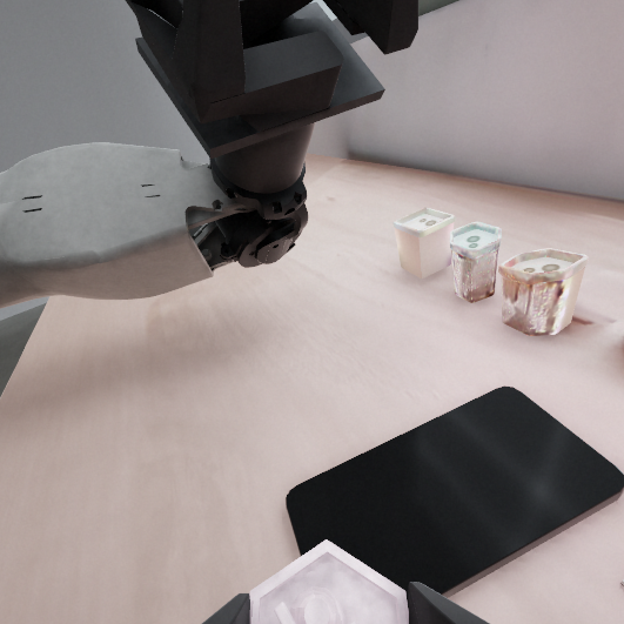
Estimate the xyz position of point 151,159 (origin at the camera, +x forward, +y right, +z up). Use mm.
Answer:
(243, -110, 104)

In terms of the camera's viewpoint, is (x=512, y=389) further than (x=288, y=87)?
Yes

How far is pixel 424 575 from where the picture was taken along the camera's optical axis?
0.461 feet

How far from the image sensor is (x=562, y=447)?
17.0 centimetres

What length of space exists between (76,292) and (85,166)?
9.3 cm

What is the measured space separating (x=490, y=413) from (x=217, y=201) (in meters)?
0.22

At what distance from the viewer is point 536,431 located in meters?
0.18

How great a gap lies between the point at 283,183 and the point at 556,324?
202 millimetres

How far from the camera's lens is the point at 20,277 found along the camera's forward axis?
0.24 m

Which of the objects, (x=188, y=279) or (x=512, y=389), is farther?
(x=188, y=279)

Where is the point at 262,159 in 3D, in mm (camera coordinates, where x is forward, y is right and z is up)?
(193, -27, 83)

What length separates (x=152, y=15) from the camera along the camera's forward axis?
13.2 centimetres

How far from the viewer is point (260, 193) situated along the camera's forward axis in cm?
22.3

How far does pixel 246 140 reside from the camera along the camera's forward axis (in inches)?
6.25

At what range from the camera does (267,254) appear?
10.88 inches

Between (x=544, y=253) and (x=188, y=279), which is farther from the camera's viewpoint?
(x=188, y=279)

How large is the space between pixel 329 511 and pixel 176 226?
194mm
